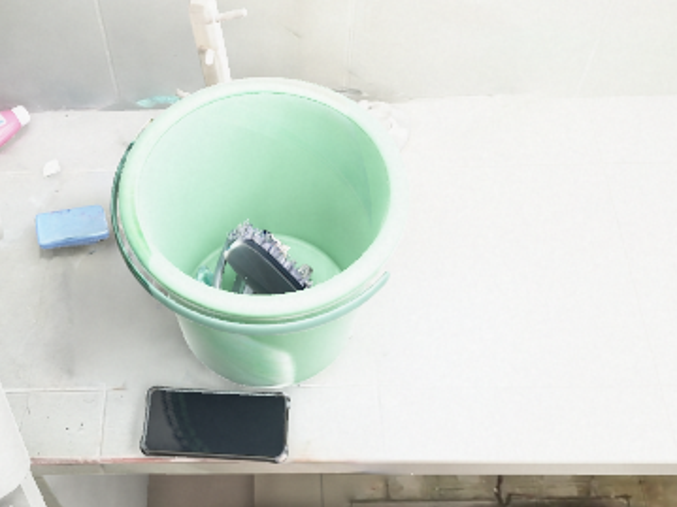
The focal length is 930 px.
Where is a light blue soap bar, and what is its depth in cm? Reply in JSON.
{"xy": [72, 225], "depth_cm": 128.4}
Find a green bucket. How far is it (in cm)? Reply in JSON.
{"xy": [323, 196], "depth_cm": 118.8}
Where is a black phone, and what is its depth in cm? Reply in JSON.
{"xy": [195, 423], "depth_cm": 114.6}
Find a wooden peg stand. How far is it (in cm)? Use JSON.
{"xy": [208, 10], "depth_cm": 110.7}
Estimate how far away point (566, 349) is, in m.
1.184
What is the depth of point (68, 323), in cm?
124.5
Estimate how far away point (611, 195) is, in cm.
130.8
